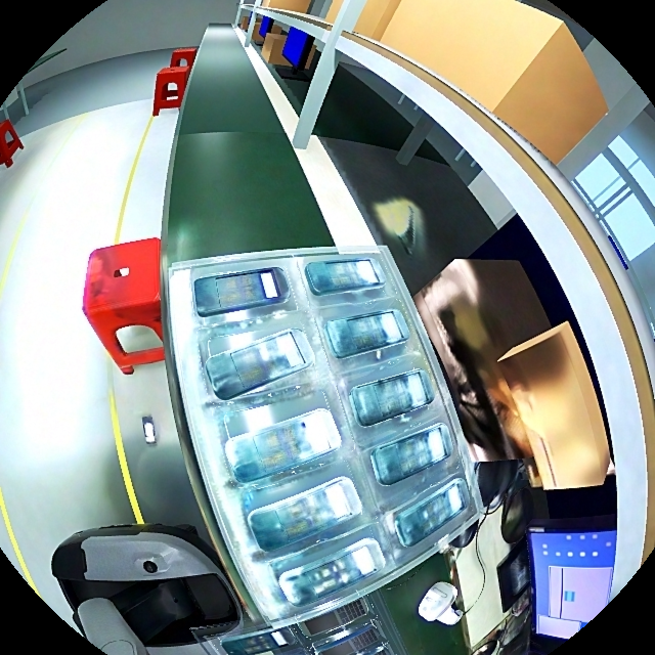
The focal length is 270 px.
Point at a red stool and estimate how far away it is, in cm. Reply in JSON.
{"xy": [141, 297], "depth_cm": 71.9}
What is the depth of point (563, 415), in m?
0.295
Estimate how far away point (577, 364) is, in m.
0.283
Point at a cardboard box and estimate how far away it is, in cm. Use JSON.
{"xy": [564, 436], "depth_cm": 29.3}
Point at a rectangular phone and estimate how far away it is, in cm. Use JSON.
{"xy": [242, 362], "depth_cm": 29.6}
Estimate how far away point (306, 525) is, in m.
0.243
